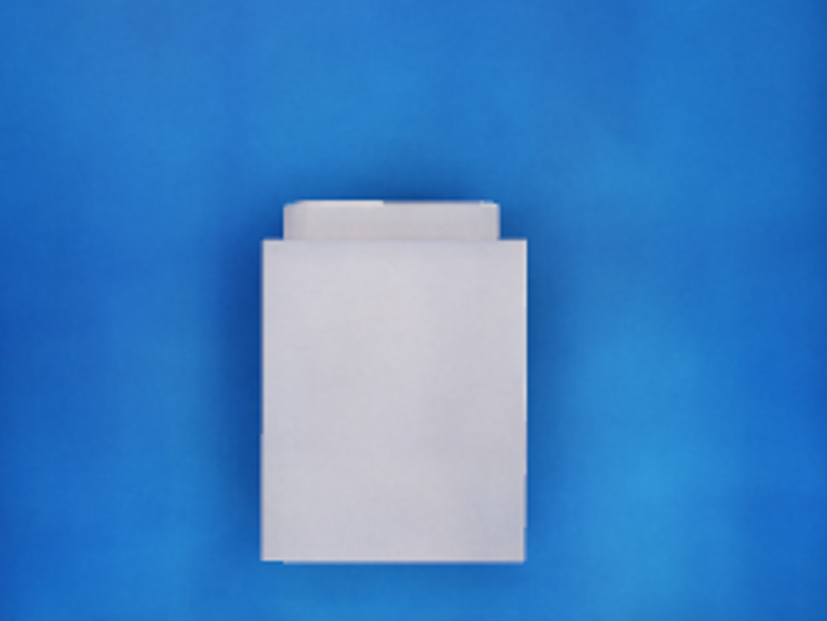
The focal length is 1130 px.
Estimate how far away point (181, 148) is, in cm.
14.9
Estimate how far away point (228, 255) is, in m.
0.150
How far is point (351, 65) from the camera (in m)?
0.149
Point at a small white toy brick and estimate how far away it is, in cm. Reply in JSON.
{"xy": [405, 302], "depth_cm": 13.4}
